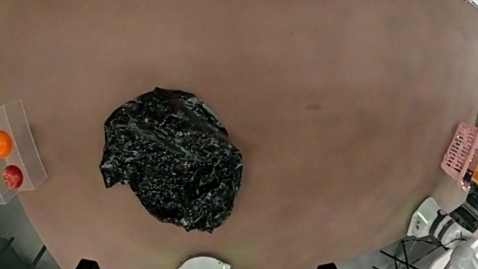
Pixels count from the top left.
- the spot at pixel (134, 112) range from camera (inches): 18
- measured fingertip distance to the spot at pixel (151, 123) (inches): 15
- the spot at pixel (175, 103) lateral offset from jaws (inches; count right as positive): -3
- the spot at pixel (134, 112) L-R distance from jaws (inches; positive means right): -6
